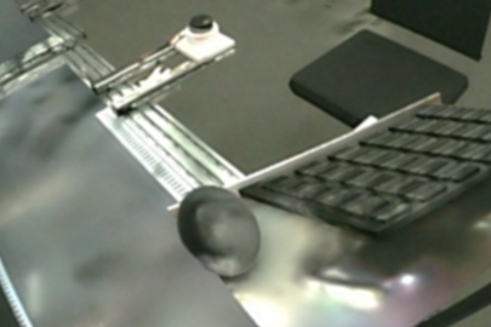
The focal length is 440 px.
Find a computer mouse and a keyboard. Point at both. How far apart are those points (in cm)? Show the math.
Computer mouse: at (217, 221), depth ≈ 30.0 cm
Keyboard: at (403, 161), depth ≈ 32.2 cm
Offset in the image plane ≈ 15.2 cm
Depth offset = 32.2 - 30.0 = 2.2 cm
Straight-line distance = √(offset in the image plane² + depth offset²) = √(15.2² + 2.2²) = 15.4 cm
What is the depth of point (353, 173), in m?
0.333
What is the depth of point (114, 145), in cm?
92.1
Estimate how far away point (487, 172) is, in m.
0.281
